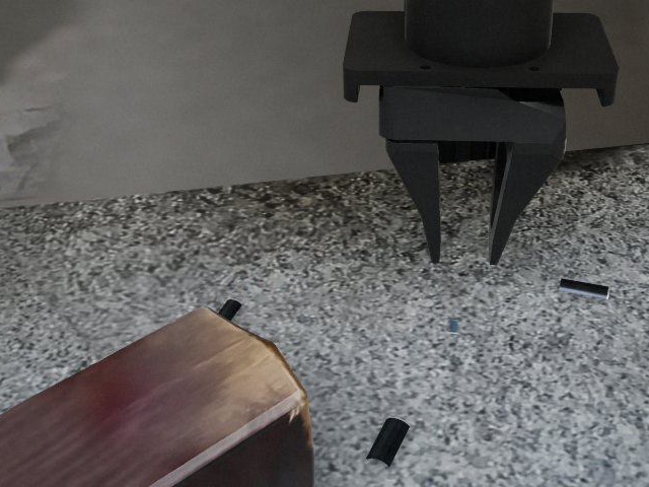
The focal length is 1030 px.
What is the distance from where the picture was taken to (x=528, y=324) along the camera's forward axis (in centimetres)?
49.7

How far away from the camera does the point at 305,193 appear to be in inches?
22.98

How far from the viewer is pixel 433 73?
1.248 feet

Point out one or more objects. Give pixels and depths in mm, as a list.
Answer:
- small black cylinder [592, 290]: 509 mm

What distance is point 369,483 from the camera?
428mm

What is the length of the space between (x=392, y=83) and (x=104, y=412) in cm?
15.8

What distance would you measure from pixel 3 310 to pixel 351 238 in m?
0.182

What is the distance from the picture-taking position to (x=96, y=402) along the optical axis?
1.193 feet

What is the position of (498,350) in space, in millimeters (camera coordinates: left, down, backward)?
(-82, 50, -484)

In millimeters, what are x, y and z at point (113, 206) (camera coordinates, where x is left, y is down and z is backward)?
(119, -21, -580)

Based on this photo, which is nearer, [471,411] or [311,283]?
[471,411]

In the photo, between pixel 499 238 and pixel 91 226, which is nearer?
pixel 499 238

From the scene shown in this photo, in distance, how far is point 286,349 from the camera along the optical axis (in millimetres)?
489

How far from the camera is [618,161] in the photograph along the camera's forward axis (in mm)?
597

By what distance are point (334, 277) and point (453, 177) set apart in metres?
0.109

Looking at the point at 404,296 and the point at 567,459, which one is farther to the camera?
the point at 404,296

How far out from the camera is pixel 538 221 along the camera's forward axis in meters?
0.557

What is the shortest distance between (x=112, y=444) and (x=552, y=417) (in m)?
0.200
